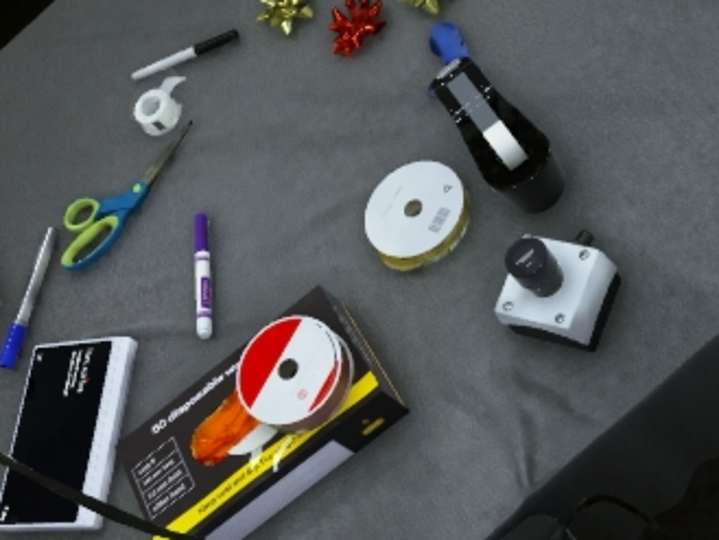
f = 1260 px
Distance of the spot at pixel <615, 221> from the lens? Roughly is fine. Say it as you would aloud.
One hundred eight centimetres.

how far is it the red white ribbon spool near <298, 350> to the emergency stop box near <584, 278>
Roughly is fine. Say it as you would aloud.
Twenty-five centimetres.

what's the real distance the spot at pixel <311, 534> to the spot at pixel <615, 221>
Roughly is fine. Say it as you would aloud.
Thirty-eight centimetres.

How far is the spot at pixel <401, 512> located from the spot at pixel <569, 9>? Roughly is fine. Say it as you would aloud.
Fifty centimetres.

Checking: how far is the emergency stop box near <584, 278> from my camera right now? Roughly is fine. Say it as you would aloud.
One hundred one centimetres.

